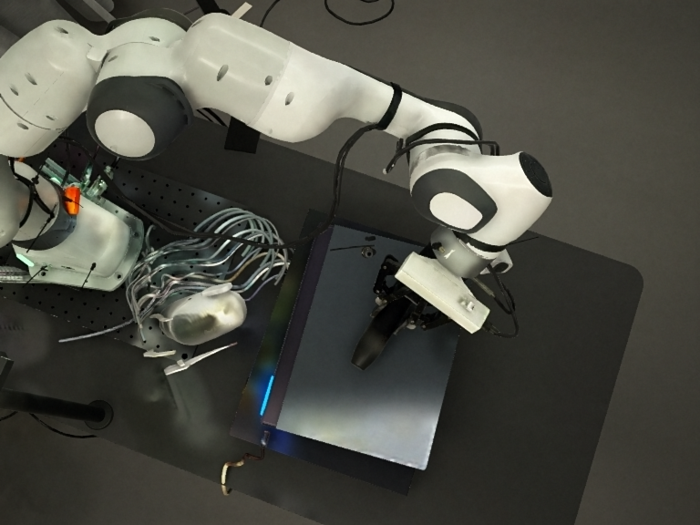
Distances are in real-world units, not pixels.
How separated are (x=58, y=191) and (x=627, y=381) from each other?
1.62m

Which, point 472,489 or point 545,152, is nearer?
point 472,489

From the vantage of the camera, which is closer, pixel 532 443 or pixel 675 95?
pixel 532 443

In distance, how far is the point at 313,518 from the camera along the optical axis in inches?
53.02

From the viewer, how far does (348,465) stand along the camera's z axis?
4.184 ft

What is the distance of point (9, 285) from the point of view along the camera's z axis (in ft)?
4.72

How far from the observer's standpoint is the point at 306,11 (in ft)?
8.29

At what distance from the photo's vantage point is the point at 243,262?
1.42m

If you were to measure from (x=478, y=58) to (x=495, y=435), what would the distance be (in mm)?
1451

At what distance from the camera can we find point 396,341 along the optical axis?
127.2cm

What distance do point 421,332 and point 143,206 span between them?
57.2cm

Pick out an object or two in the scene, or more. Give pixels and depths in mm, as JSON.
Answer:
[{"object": "black cylinder", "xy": [364, 357], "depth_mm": 1223}]

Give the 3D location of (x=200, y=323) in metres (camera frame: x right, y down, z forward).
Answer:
(-0.245, 0.100, 1.329)

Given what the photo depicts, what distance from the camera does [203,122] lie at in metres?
1.52

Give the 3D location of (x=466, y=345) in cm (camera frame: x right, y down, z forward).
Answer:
(20.3, 14.5, 140.6)

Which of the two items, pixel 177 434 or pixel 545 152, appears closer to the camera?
pixel 177 434

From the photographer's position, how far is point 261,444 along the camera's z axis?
4.128 feet

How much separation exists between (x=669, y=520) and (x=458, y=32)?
153.7 centimetres
